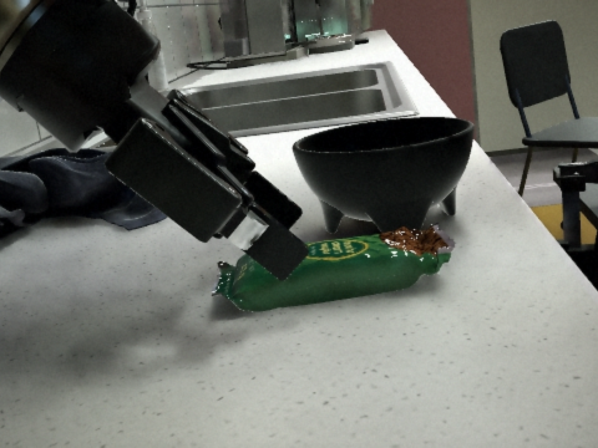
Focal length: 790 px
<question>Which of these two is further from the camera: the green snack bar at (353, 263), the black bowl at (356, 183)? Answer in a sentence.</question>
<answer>Of the green snack bar at (353, 263) and the black bowl at (356, 183), the more distant from the viewpoint is the black bowl.</answer>
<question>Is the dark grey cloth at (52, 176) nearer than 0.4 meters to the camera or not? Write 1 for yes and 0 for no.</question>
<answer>0</answer>
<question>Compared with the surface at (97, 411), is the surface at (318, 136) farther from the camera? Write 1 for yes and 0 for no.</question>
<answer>1</answer>
